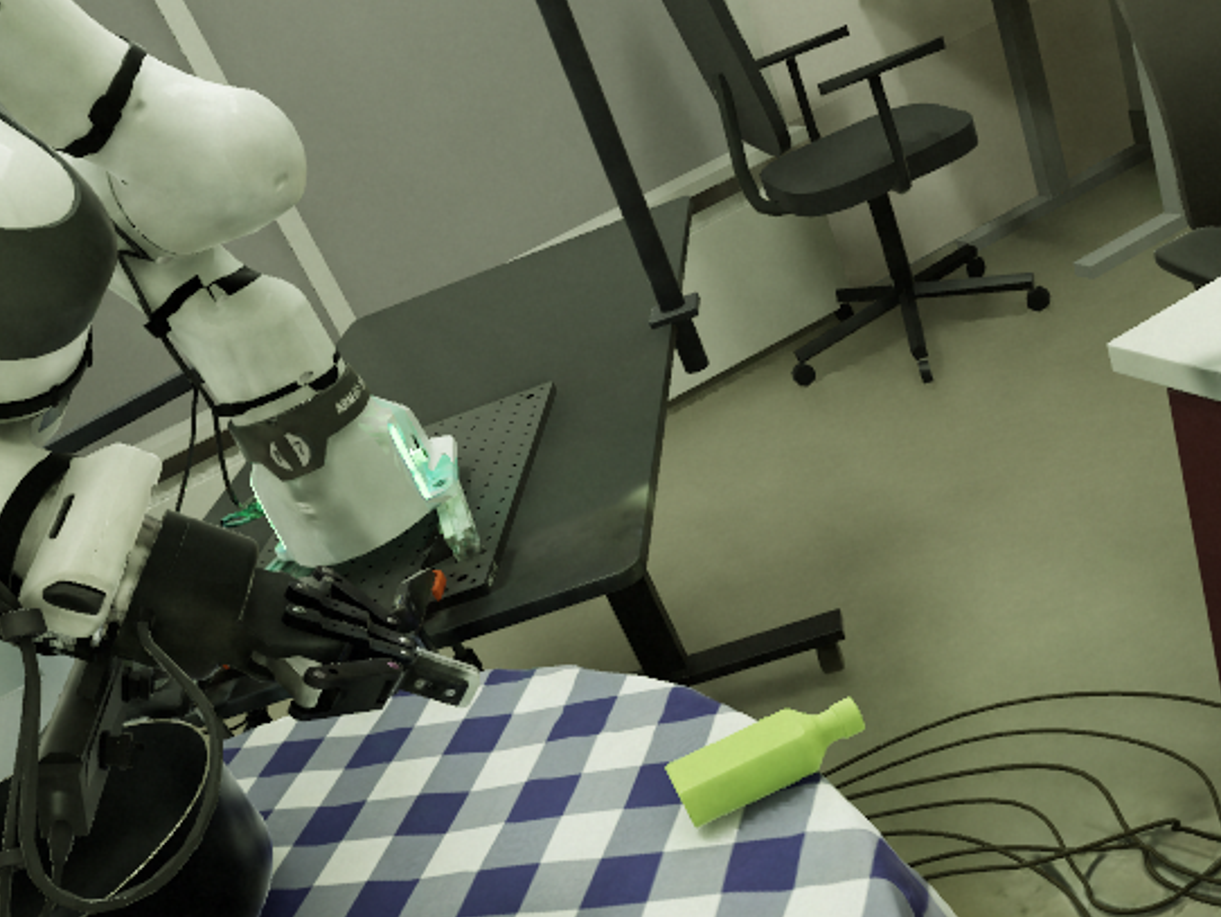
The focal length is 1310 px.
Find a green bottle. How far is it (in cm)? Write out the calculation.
Pixel: (753, 771)
Edges: (680, 797), (860, 712)
Size in the image = √((860 − 680)² + (797 − 712)²) = 199 px
Real size ≈ 11.8 cm
Depth = focal length × real size / size in the image = 1310 × 11.8 / 199 = 77.7 cm
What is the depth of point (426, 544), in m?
1.185
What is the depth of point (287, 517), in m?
1.177
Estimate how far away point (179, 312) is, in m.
1.079
